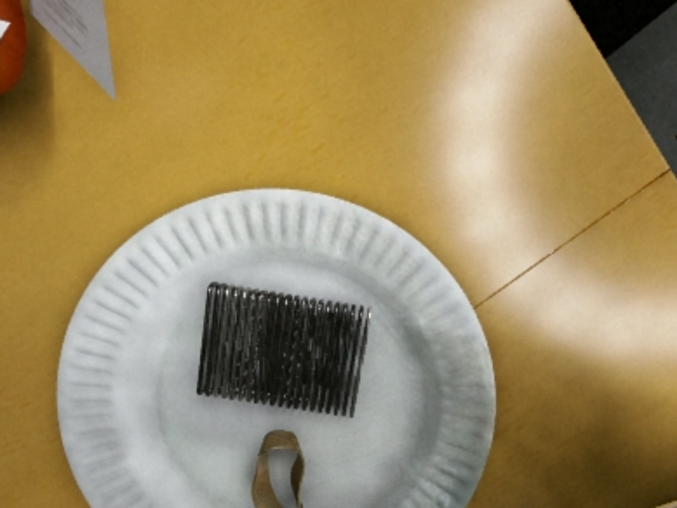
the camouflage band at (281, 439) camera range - 17.4 cm
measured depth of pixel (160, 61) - 19.1 cm
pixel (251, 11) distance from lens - 18.6 cm
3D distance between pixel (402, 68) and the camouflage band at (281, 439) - 20.1 cm
